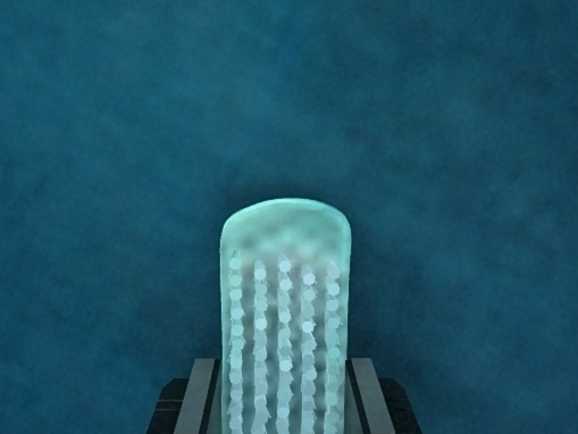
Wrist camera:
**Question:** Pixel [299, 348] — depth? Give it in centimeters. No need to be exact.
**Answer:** 17cm.

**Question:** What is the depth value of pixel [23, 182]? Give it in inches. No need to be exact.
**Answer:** 7in.

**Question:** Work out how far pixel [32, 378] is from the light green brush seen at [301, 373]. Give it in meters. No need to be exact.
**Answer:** 0.09m.

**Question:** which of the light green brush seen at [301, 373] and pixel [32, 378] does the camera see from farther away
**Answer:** Pixel [32, 378].

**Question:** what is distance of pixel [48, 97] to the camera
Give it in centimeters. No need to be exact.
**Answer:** 18cm.

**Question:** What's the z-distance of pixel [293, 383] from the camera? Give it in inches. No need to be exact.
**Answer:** 7in.

